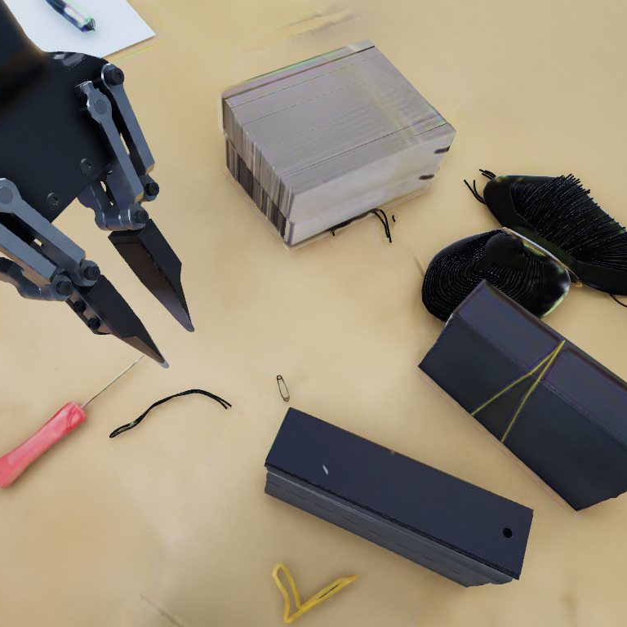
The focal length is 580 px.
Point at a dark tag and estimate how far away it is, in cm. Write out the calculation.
Position in the image: (403, 485)
Endpoints: (276, 434), (527, 542)
Size in the image = √((527 − 276)² + (542 − 434)²) = 273 px
True size ≈ 12.7 cm
Depth = focal length × true size ÷ size in the image = 580 × 12.7 ÷ 273 = 27.0 cm
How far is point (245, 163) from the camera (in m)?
0.430
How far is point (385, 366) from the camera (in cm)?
39.8
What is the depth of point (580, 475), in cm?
33.6
